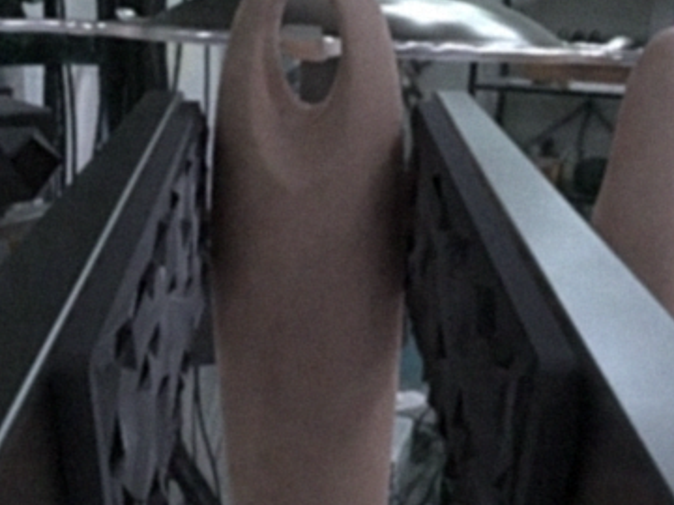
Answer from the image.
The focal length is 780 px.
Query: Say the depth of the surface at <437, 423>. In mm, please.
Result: 67mm.
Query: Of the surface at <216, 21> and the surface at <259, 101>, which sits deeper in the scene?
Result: The surface at <216, 21>.
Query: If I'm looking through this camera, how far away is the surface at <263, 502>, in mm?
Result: 97mm.
